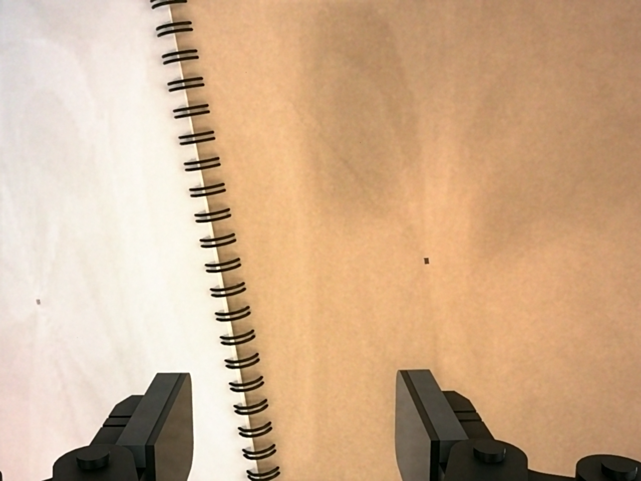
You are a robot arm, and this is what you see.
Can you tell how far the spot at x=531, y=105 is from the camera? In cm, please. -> 19.7
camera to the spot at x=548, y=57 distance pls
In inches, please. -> 7.6
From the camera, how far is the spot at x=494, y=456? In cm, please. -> 10.8
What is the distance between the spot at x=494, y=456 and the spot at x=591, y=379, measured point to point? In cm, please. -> 11.8
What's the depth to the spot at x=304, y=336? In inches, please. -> 9.3
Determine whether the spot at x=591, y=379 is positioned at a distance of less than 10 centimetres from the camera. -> nope
